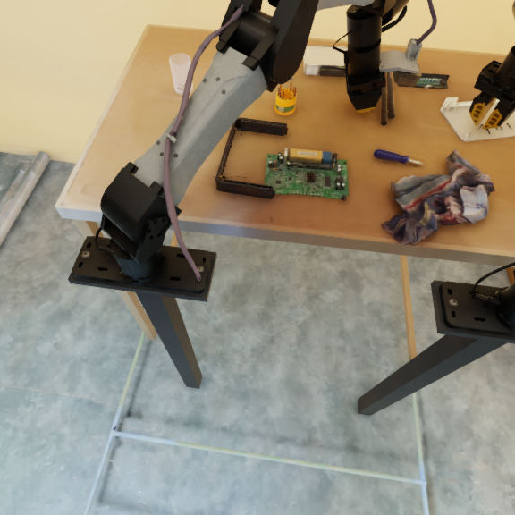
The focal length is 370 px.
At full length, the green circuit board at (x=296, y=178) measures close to 149 millimetres.
